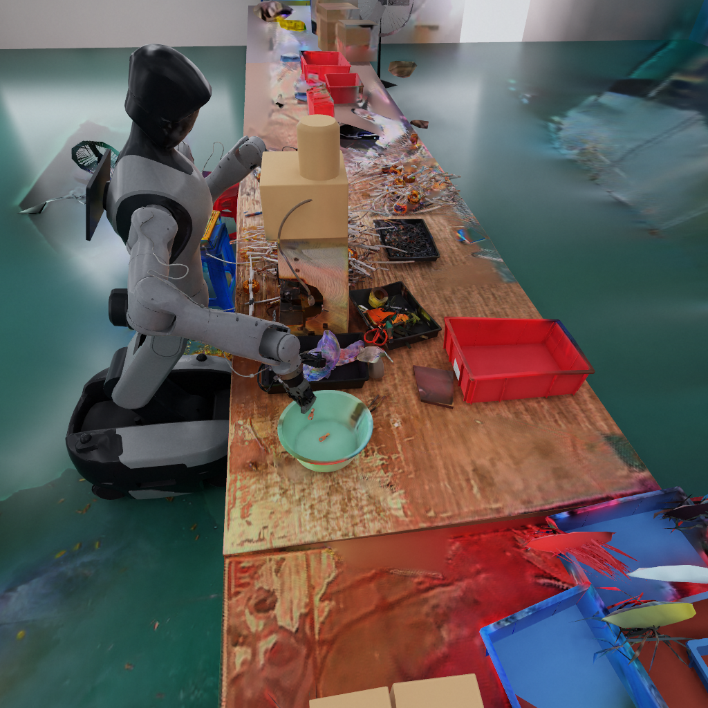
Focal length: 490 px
Q1. I'd like the distance from the camera to the pale green basin at pixel (348, 413).
[A] 8 ft
[B] 5 ft
[C] 3 ft
A1. [B] 5 ft

Q2. Is the gap between the camera and the dark brown board at pixel (435, 390) smaller than 10 ft?
[A] No
[B] Yes
A2. [B] Yes

Q3. Kindly provide the distance between the pale green basin at pixel (348, 413) and the tan machine at pixel (290, 189). I need it in feet. A rough figure will do.
A3. 2 ft

Q4. Estimate the camera's range to the spot at pixel (183, 386).
[A] 27 ft
[B] 14 ft
[C] 7 ft
[D] 4 ft
A4. [C] 7 ft

Q5. More than 10 ft between the camera and the tan machine at pixel (290, 189)?
[A] No
[B] Yes
A5. [A] No

Q6. the depth at the black tray at pixel (426, 328)?
[A] 6 ft
[B] 12 ft
A6. [A] 6 ft

